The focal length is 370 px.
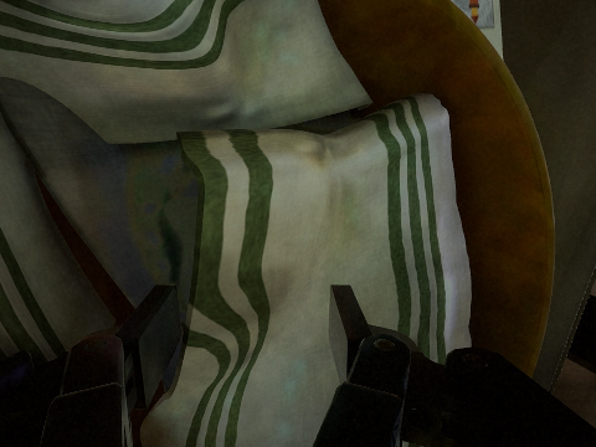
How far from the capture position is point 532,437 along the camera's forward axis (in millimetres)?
67

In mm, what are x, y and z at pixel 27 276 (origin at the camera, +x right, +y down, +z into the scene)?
(-64, 12, 85)

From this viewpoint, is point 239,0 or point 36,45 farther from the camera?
point 239,0

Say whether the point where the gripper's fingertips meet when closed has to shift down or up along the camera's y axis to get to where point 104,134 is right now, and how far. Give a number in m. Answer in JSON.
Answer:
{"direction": "up", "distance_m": 0.061}

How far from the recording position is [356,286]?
0.195m

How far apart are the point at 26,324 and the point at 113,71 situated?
0.249 feet

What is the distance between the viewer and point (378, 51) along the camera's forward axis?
204 mm

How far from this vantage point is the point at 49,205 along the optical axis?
0.155m

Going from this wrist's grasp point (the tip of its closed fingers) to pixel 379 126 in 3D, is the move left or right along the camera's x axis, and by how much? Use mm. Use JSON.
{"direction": "right", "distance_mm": 56}

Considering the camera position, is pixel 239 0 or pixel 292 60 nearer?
pixel 239 0

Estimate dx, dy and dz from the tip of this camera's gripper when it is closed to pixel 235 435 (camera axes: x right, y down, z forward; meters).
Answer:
(-0.012, 0.064, 0.026)

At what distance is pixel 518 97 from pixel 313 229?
13.5 cm

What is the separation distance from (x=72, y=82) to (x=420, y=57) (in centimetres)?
16.7

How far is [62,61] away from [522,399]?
138 mm

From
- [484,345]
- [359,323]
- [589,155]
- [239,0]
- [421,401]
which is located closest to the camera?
[421,401]

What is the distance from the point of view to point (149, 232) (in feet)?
0.480

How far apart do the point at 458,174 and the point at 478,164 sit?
0.56 inches

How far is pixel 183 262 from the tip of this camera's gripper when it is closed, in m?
0.050

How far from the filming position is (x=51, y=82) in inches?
4.09

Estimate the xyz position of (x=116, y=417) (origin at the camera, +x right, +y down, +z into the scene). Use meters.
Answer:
(-0.030, 0.032, 0.061)

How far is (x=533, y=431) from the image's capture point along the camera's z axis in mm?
67

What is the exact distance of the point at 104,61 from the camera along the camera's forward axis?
10.9cm

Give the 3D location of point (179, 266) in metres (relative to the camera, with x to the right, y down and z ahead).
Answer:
(-0.054, 0.020, 0.169)

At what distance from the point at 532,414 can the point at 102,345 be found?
0.091 metres

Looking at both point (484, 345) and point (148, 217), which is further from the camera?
point (484, 345)

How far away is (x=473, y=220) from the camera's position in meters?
0.247

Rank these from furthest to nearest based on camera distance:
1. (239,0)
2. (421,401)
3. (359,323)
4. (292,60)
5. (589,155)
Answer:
(589,155) → (292,60) → (239,0) → (359,323) → (421,401)
